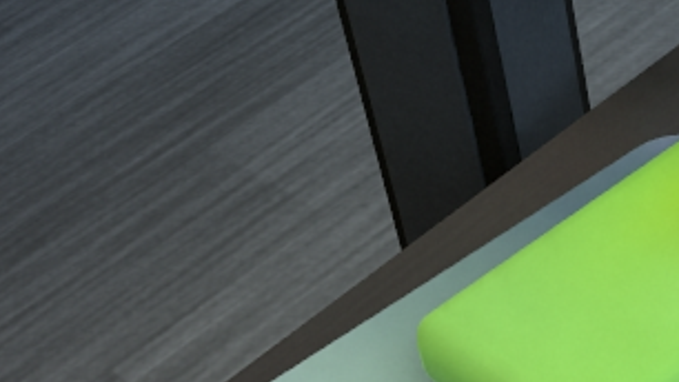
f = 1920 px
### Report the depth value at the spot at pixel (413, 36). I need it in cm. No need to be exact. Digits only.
117

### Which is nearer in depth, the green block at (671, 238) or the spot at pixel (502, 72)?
green block at (671, 238)

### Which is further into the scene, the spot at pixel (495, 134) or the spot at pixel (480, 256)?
spot at pixel (495, 134)

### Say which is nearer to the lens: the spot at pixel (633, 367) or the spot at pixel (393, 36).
spot at pixel (633, 367)

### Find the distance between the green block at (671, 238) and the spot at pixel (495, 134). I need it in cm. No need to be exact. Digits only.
35

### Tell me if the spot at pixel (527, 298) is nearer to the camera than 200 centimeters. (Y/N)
Y

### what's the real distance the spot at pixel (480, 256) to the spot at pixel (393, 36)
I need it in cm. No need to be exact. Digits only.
27

